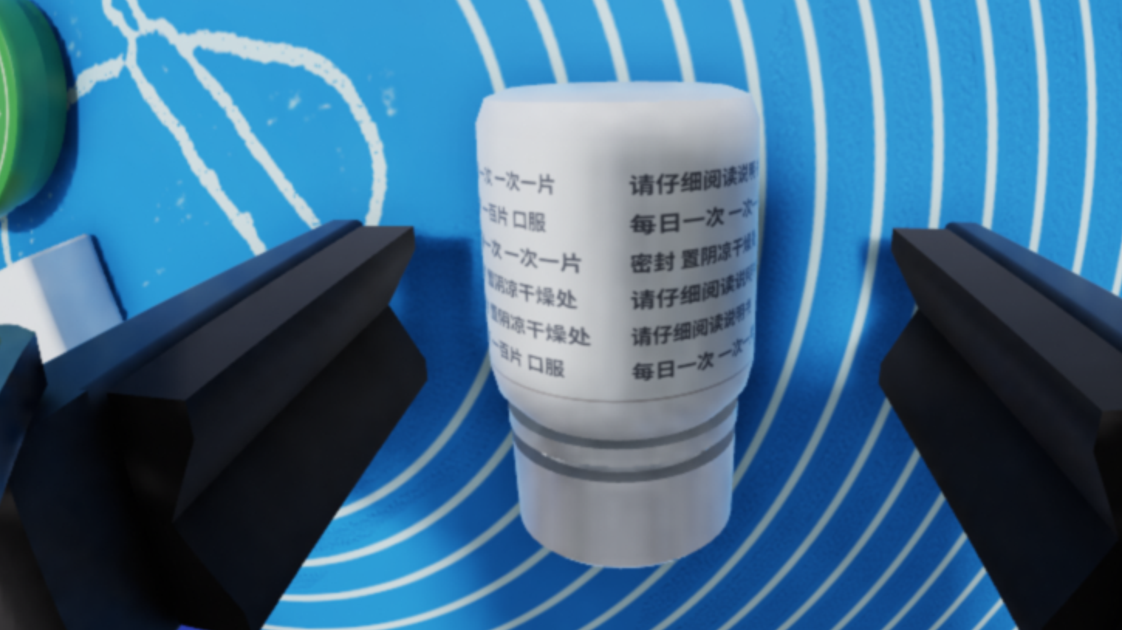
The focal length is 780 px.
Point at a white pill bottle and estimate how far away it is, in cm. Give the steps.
Position in the image: (622, 361)
Edges: (617, 82), (617, 471)
Size in pixels = 471 − 82 = 389 px
True size ≈ 4.7 cm
Depth = focal length × true size ÷ size in pixels = 780 × 4.7 ÷ 389 = 9.4 cm
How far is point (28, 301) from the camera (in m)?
0.105
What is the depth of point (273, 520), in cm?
6.0
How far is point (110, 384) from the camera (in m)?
0.047
